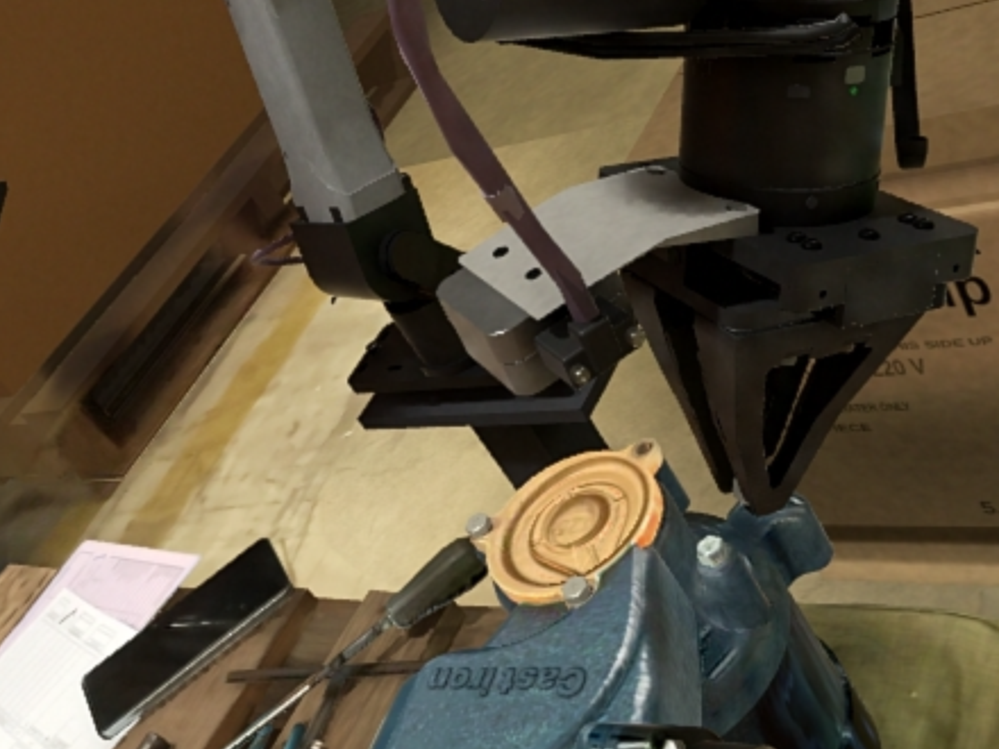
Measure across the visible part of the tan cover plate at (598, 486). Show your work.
Actual span ≈ 8.2 cm
Edges: (504, 590), (659, 447)
Span in the image = √((659 - 504)² + (590 - 447)²) = 211 px
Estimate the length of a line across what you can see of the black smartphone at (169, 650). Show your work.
Actual span ≈ 16.4 cm
Edges: (90, 712), (282, 563)
Span in the image = √((282 - 90)² + (712 - 563)²) = 243 px
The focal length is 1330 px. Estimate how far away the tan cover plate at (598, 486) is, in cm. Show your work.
Depth = focal length × actual span / span in the image = 1330 × 8.2 / 211 = 51.7 cm
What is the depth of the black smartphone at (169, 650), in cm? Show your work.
Depth = focal length × actual span / span in the image = 1330 × 16.4 / 243 = 89.8 cm
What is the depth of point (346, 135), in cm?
84.4
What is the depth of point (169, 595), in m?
0.992
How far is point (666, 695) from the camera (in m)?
0.446
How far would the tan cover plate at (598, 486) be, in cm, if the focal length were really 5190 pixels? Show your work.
Depth = focal length × actual span / span in the image = 5190 × 8.2 / 211 = 201.7 cm
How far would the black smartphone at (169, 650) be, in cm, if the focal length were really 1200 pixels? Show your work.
Depth = focal length × actual span / span in the image = 1200 × 16.4 / 243 = 81.0 cm
